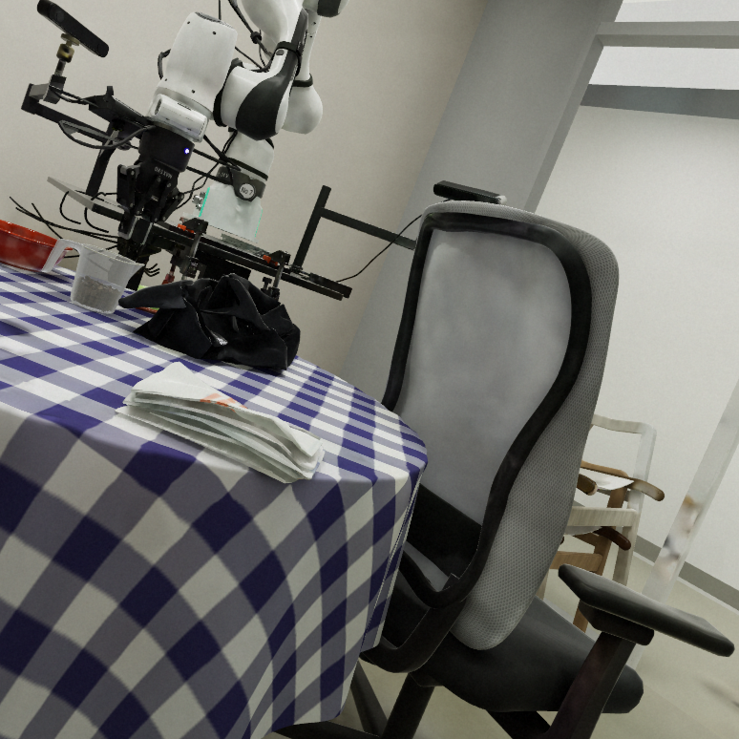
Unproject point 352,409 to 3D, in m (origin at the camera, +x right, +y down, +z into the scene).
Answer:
(-0.026, 0.059, 1.006)

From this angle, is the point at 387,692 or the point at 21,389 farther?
the point at 387,692

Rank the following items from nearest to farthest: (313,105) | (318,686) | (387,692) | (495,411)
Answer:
(318,686) < (495,411) < (313,105) < (387,692)

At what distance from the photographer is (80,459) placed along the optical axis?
494 millimetres

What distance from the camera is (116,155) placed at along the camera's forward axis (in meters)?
2.30

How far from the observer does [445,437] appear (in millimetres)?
1076

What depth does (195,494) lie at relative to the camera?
53.8 centimetres

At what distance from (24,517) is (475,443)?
26.99 inches

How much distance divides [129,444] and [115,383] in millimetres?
165

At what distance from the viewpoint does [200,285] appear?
3.179 feet

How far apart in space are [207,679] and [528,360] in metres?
0.60

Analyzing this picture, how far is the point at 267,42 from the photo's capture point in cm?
140.4

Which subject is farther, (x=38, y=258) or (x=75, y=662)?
(x=38, y=258)

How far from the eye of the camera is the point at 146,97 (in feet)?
7.53

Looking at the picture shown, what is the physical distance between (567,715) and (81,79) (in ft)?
7.33

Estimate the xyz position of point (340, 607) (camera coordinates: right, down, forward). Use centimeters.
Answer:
(-3.1, 25.1, 71.0)

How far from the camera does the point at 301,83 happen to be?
57.64 inches
